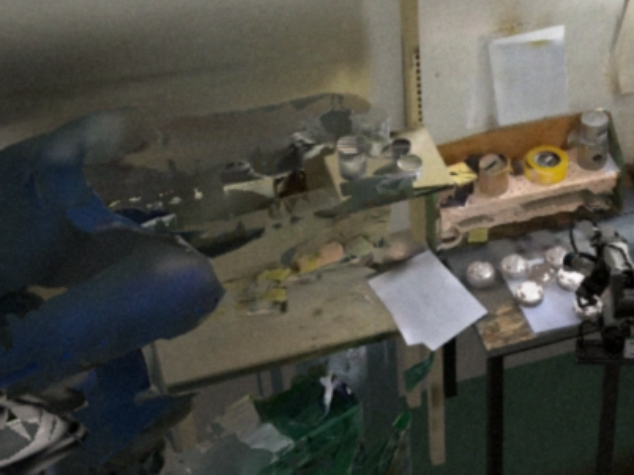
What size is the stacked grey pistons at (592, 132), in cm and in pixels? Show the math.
True size ≈ 19.1 cm
Edges: (592, 110), (592, 171)
Size in pixels = 171 − 110 = 61 px
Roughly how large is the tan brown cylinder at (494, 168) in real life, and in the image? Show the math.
True size ≈ 13.3 cm
Edges: (494, 153), (494, 196)
Size in pixels = 196 − 153 = 43 px
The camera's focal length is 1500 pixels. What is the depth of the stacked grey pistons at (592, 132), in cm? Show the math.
Depth = focal length × true size / size in pixels = 1500 × 19.1 / 61 = 469.7 cm
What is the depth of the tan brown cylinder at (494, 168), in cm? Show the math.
Depth = focal length × true size / size in pixels = 1500 × 13.3 / 43 = 464.0 cm
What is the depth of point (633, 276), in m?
3.85
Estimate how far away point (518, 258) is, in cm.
445.8
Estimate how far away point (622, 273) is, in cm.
387.4
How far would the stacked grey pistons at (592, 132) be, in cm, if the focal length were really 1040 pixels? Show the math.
Depth = focal length × true size / size in pixels = 1040 × 19.1 / 61 = 325.6 cm
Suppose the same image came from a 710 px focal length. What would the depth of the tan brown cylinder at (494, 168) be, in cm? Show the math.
Depth = focal length × true size / size in pixels = 710 × 13.3 / 43 = 219.6 cm
